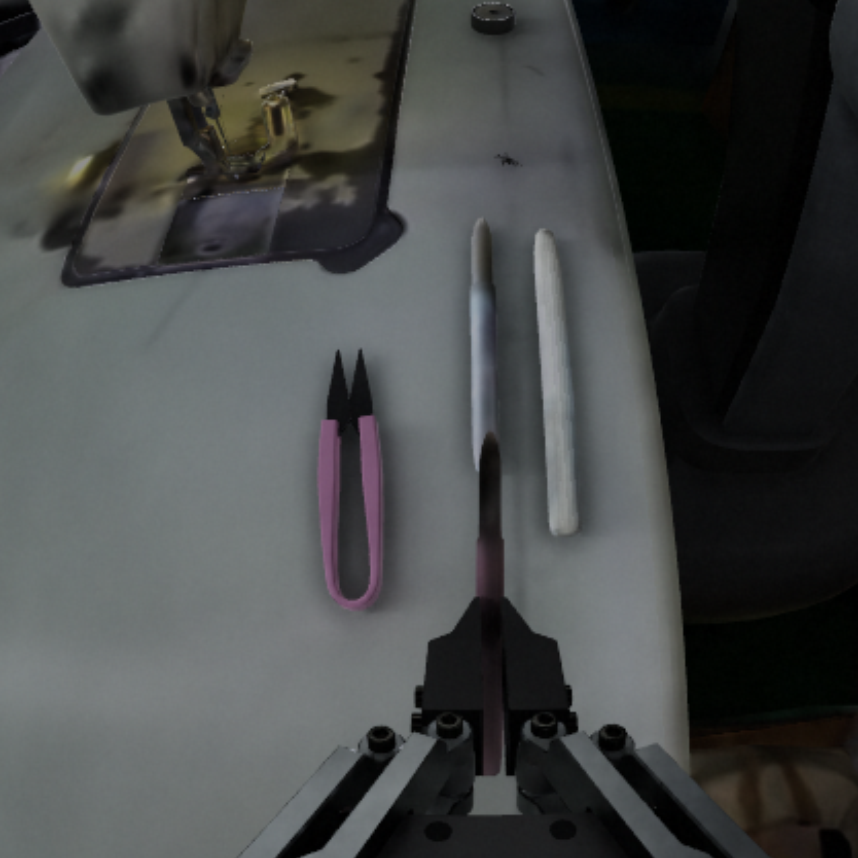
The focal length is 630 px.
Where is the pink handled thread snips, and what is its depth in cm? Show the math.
Location: (338, 416)
Opposite edges: (317, 479), (382, 479)
Size in the image = 382 - 317 = 65 px
Physical size ≈ 2.5 cm
Depth = focal length * physical size / size in the image = 630 * 2.5 / 65 = 24.2 cm
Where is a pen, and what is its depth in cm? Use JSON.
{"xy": [488, 334], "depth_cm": 25.2}
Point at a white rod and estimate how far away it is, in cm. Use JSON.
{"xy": [562, 426], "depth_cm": 23.4}
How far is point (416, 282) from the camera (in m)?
0.28
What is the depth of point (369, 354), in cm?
26.0
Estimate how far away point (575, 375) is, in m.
0.26
